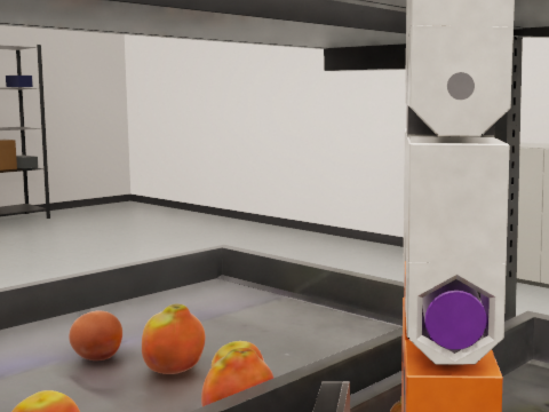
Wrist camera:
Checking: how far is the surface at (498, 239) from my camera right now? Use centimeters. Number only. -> 15.4
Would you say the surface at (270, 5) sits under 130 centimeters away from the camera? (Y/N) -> Y
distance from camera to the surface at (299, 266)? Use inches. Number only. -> 60.5
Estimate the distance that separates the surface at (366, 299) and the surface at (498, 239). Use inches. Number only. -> 49.8
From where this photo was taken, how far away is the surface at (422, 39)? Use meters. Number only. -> 0.150
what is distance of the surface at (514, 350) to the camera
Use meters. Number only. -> 1.079
